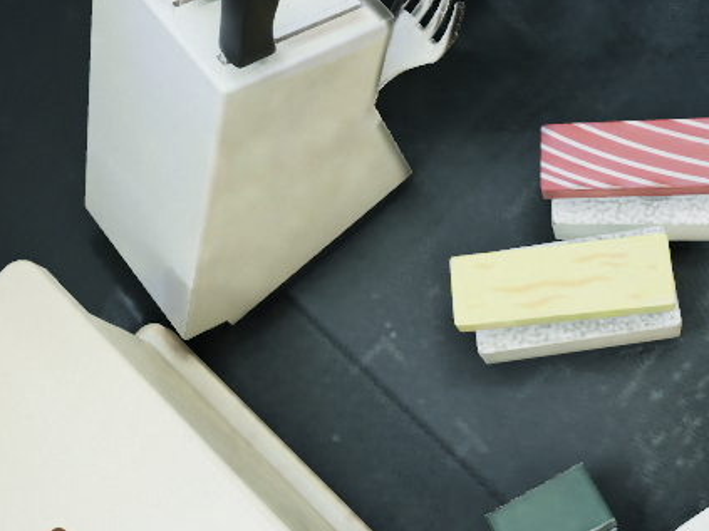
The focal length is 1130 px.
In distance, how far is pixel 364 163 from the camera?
40.7 cm

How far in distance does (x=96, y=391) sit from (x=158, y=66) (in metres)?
0.099

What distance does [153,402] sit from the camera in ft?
1.073

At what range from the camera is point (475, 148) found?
1.445 ft

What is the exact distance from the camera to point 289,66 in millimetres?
329

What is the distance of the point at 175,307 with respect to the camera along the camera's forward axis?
16.47 inches

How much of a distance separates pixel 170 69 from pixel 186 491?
123 mm

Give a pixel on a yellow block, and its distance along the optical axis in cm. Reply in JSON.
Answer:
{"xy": [555, 287], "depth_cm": 38.4}

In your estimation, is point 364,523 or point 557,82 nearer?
point 364,523

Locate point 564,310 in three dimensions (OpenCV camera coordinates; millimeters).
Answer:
(71, 15, 381)

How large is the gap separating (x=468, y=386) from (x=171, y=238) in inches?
4.74

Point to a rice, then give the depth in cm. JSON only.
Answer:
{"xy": [661, 324], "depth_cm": 38.4}

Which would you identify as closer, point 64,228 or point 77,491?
point 77,491

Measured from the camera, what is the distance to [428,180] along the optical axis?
442 millimetres

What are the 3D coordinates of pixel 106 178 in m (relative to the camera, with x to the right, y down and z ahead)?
(-0.091, -0.032, 0.419)

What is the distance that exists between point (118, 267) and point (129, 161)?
3.22 inches

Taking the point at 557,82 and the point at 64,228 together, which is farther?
the point at 64,228

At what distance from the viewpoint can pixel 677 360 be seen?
40.1 cm

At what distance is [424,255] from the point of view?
43.4cm
